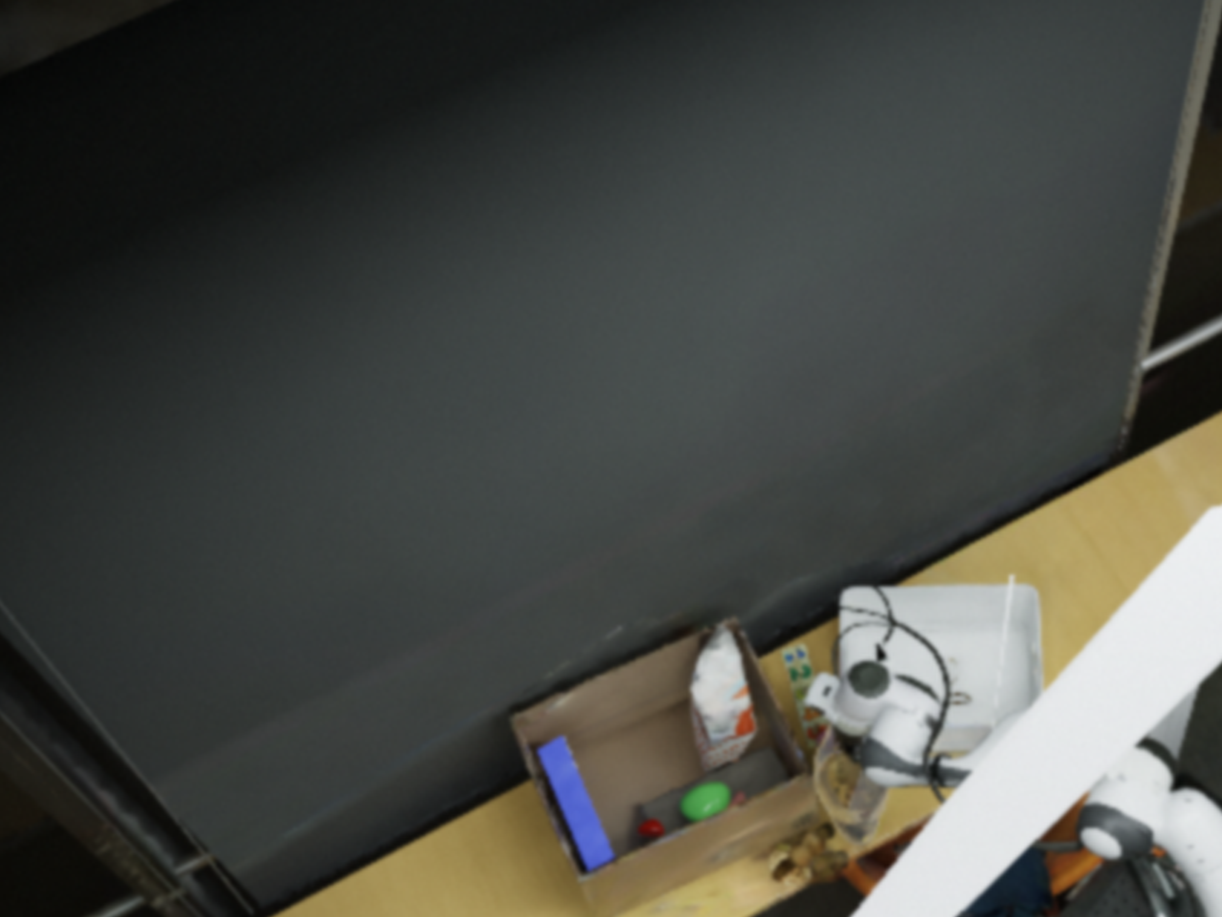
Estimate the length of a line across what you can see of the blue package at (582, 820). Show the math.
Actual size ≈ 25.2 cm
Endpoints: (550, 742), (601, 865)
Size in the image = √((601 - 550)² + (865 - 742)²) = 133 px
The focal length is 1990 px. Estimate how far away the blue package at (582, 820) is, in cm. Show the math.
Depth = focal length · actual size / size in the image = 1990 · 25.2 / 133 = 377.1 cm
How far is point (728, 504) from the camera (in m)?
3.516
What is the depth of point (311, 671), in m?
3.247
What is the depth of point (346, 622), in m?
3.179
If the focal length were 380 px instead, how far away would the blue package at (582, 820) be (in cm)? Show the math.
Depth = focal length · actual size / size in the image = 380 · 25.2 / 133 = 72.0 cm
